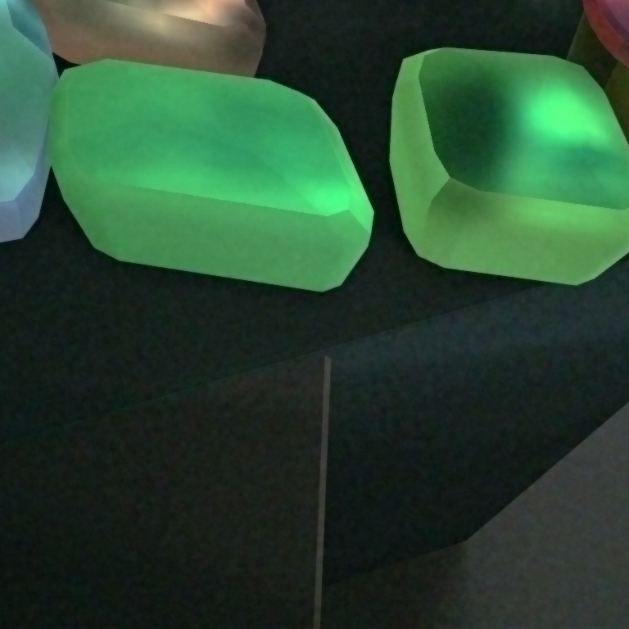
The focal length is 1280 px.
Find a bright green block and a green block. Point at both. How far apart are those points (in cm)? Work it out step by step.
Bright green block: pixel (309, 208), depth ≈ 22.8 cm
Green block: pixel (566, 205), depth ≈ 23.4 cm
Gap across the image ≈ 4.7 cm
Depth gap = 23.4 − 22.8 = 0.6 cm
Distance = √(gap across the image² + depth gap²) = √(4.7² + 0.6²) = 4.7 cm
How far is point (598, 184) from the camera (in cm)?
23.2
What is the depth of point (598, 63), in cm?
24.2
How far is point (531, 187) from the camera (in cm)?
23.2
